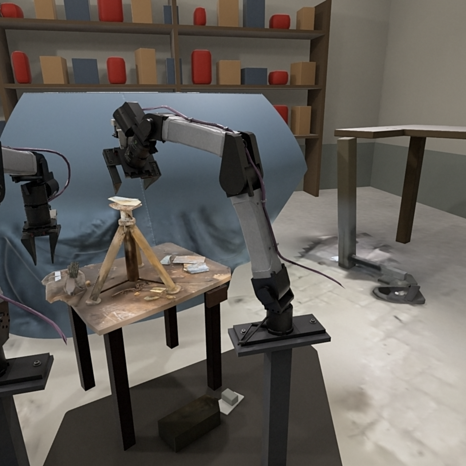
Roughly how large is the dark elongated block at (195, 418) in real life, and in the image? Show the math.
Physical size ≈ 19.7 cm
Endpoints: (162, 439), (219, 405)
Size in the image = sqrt((219 - 162)^2 + (439 - 405)^2) = 66 px
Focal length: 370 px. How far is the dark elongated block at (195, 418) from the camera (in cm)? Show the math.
Distance = focal length * physical size / size in the image = 370 * 19.7 / 66 = 110.4 cm
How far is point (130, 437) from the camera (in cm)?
112.6
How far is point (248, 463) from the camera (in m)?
1.082
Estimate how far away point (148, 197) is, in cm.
155.6
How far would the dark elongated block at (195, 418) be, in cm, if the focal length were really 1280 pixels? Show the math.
Distance = focal length * physical size / size in the image = 1280 * 19.7 / 66 = 382.1 cm
